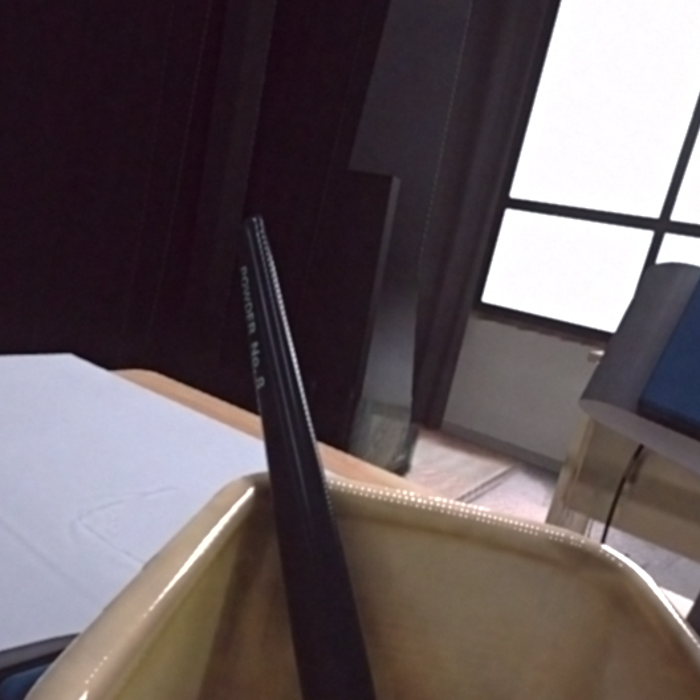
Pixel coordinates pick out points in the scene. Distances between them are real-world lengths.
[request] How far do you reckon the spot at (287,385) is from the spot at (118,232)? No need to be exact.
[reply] 138 centimeters
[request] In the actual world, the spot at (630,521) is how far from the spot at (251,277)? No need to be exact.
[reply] 158 centimeters
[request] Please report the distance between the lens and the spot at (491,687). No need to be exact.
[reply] 11 centimeters
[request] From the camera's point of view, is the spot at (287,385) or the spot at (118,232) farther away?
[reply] the spot at (118,232)
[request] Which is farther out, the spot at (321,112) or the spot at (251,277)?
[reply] the spot at (321,112)
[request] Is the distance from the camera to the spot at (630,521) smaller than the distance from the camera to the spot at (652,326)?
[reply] no
